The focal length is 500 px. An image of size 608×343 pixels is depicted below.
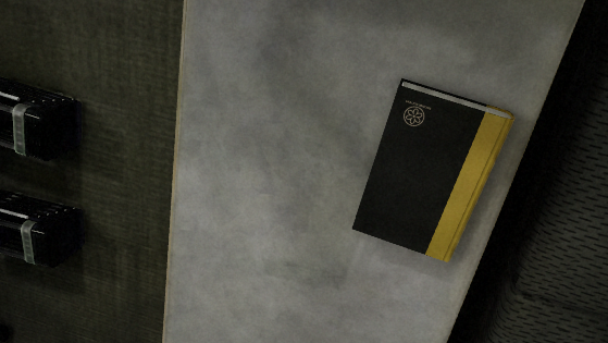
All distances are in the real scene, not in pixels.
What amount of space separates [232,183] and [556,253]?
1.850 feet

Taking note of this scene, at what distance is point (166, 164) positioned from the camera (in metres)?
1.45

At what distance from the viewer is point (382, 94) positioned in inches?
29.91

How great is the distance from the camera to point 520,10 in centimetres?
66.9

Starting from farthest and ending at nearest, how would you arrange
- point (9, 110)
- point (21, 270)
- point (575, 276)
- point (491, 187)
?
point (21, 270) > point (9, 110) > point (575, 276) > point (491, 187)

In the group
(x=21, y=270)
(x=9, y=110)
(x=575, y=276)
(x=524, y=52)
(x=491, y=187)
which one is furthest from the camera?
(x=21, y=270)

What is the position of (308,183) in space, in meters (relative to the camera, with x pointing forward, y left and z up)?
(0.849, -0.007, -0.020)

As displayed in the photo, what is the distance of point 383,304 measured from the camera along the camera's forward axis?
898 millimetres

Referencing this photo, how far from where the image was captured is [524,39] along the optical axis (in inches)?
26.80

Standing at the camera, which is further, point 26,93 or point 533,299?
point 26,93

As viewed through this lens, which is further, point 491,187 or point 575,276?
point 575,276

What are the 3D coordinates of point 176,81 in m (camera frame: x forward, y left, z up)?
(1.345, 0.337, 0.239)

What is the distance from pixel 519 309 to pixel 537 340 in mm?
75

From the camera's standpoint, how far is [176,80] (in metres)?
1.34

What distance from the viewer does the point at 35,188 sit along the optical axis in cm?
162.5

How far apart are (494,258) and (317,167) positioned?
692 mm

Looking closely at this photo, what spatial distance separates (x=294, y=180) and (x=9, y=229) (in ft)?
3.97

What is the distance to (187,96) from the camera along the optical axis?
849 millimetres

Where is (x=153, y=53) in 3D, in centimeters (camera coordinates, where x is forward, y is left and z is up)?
(133.4, 39.4, 30.8)

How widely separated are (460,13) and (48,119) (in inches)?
43.12

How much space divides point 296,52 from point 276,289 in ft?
1.45

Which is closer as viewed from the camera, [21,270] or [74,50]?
[74,50]

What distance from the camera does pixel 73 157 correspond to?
1.53m
